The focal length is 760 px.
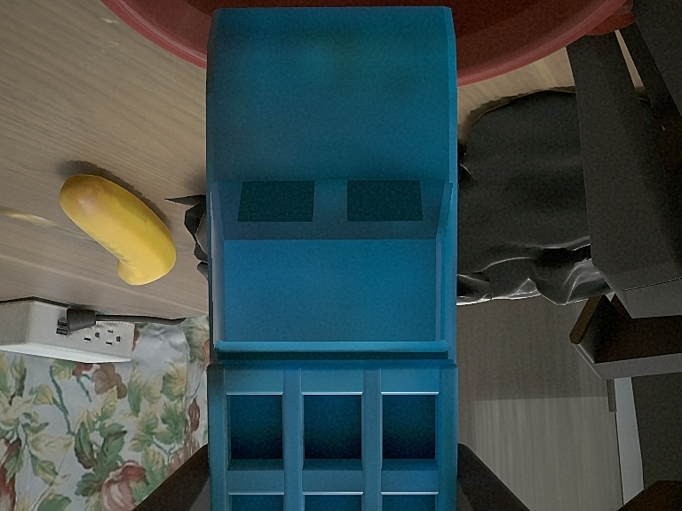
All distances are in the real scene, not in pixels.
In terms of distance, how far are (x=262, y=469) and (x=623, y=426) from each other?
1.74 m

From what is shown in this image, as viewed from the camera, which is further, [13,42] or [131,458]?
[131,458]

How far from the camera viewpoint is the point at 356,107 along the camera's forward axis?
9.6 centimetres

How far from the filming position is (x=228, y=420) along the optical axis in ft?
0.32

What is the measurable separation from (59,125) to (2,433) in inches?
21.03

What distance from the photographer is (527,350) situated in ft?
6.04

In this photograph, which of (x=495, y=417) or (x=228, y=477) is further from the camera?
(x=495, y=417)

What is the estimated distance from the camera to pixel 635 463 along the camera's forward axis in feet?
5.40

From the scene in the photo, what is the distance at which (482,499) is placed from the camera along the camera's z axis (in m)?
0.09

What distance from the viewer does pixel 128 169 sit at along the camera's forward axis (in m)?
0.42

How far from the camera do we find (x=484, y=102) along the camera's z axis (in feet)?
1.11

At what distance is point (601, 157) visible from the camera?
163 mm

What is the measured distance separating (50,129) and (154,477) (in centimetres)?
66.1

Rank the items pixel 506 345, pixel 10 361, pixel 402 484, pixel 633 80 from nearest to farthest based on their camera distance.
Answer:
pixel 402 484, pixel 633 80, pixel 10 361, pixel 506 345

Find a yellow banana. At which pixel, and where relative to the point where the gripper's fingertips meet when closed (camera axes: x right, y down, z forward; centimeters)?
(151, 243), offset (-11.5, -4.0, 35.3)

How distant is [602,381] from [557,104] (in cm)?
154.2

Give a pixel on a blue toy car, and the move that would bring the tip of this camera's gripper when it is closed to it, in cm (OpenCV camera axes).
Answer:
(360, 141), offset (0.3, -4.7, -1.7)

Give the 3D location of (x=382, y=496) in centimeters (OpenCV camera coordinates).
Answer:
(0.5, 3.1, 9.7)

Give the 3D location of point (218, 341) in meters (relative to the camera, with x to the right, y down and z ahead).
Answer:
(-0.015, 0.010, 0.091)
